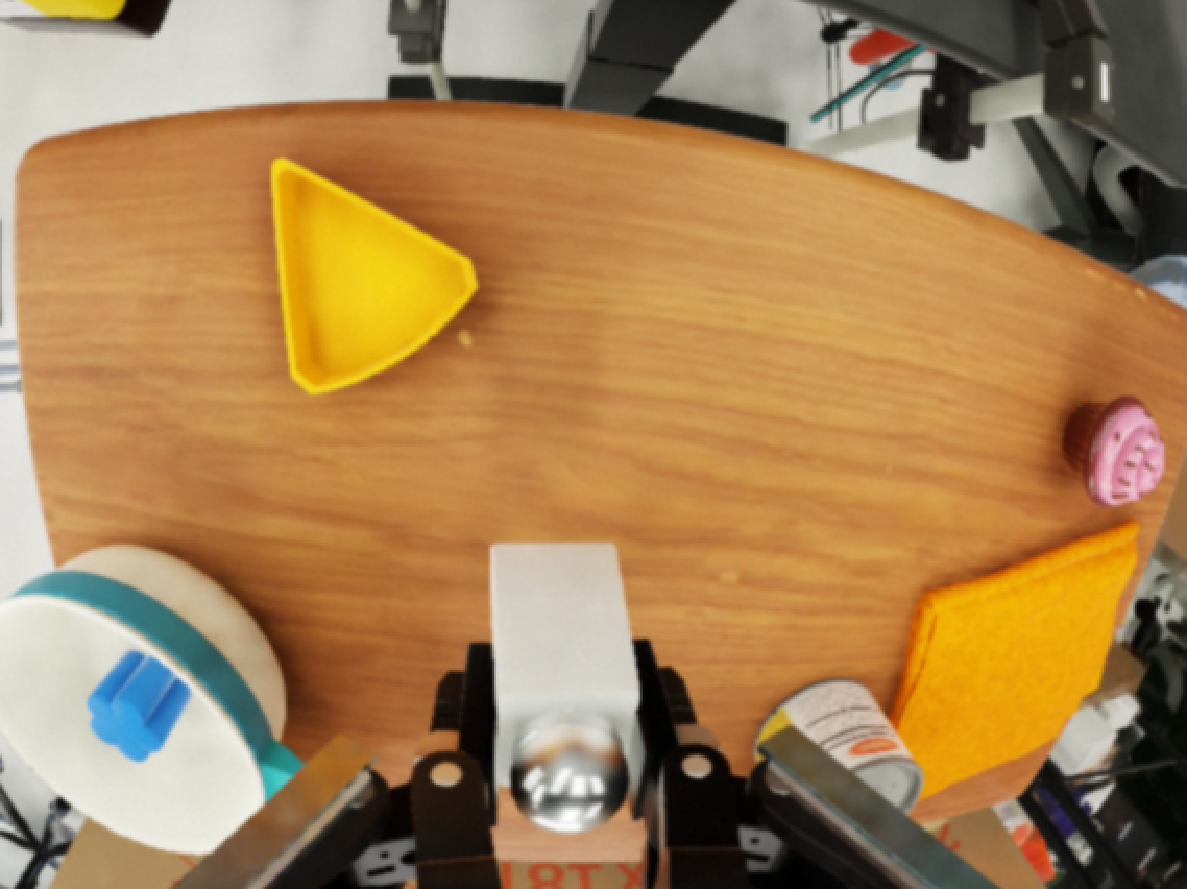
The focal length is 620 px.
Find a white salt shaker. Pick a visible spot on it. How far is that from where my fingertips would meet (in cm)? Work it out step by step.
Where the fingertips would meet: pixel (559, 676), depth ≈ 14.5 cm
White salt shaker: pixel (568, 731), depth ≈ 11.0 cm
Forward = object depth - fingertip depth = 11.0 - 14.5 = -3.5 cm
Right of the fingertips ≈ 0.0 cm
Down from the fingertips ≈ 0.0 cm
Straight-line distance = √(forward² + right² + down²) = √((-3.5)² + 0.0² + 0.0²) = 3.5 cm
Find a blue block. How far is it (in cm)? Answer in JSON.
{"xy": [147, 689], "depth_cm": 21.4}
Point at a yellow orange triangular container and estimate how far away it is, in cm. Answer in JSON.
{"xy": [347, 305], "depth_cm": 18.6}
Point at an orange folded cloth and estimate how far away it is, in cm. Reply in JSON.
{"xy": [994, 702], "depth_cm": 24.7}
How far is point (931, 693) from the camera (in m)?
0.241
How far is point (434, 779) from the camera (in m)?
0.096
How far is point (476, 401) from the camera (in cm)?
20.2
